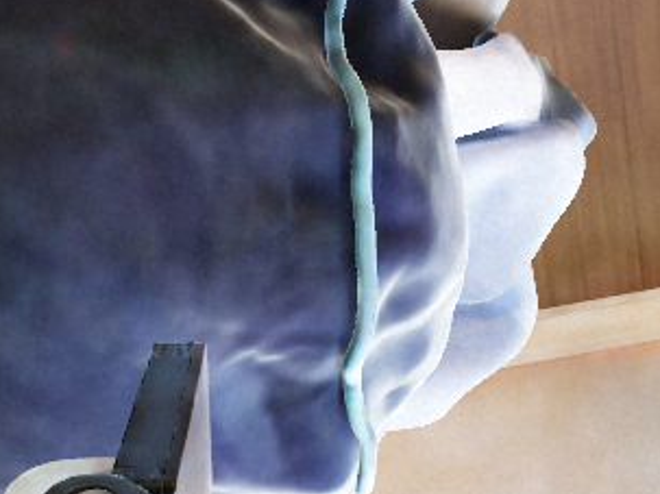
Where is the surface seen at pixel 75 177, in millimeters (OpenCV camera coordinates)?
(-49, -13, 222)

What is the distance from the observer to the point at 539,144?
1.428 feet

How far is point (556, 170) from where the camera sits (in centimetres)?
44.4

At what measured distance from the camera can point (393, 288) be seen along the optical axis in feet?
0.84

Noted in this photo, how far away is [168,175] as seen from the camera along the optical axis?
0.23 m

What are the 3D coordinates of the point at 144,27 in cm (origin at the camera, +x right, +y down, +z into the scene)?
(-3.6, -4.3, 23.0)

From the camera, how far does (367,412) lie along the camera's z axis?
0.27 metres

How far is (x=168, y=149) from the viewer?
226 mm

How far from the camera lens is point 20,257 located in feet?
0.73

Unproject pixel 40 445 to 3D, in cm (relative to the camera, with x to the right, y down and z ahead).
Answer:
(-6.3, 4.3, 25.2)

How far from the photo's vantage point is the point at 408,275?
0.26 m

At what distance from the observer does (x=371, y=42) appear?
270mm
